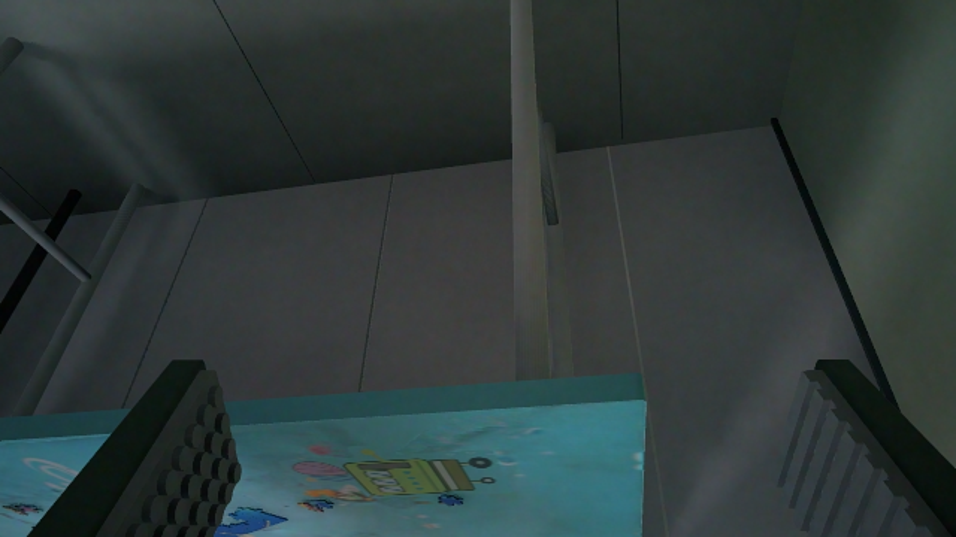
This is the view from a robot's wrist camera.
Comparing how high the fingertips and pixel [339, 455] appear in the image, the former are higher.
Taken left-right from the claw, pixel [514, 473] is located 2.2 cm right.
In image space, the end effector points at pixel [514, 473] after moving down.
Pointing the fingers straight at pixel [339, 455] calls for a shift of 10.1 cm left and 25.6 cm down.
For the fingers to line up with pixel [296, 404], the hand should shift 12.2 cm left.
